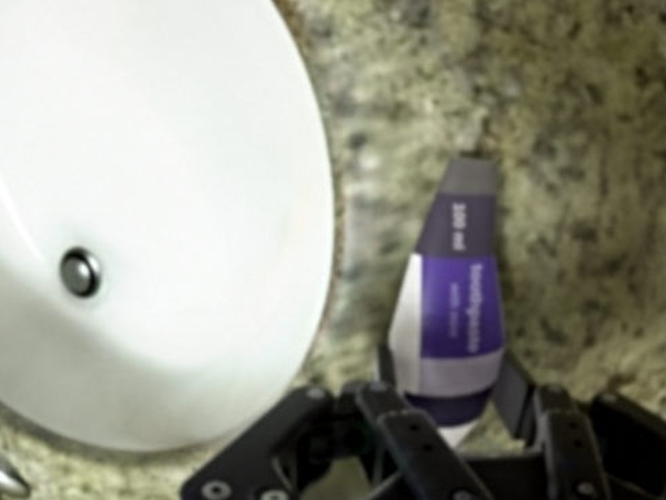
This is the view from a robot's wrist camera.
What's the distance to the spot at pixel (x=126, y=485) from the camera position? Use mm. 229 millimetres
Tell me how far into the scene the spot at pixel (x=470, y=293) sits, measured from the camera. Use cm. 14.4 centimetres
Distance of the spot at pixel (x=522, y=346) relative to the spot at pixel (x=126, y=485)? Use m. 0.254 metres
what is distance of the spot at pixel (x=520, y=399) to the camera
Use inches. 5.0 inches
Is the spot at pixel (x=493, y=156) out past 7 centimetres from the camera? yes
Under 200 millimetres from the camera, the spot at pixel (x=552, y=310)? yes
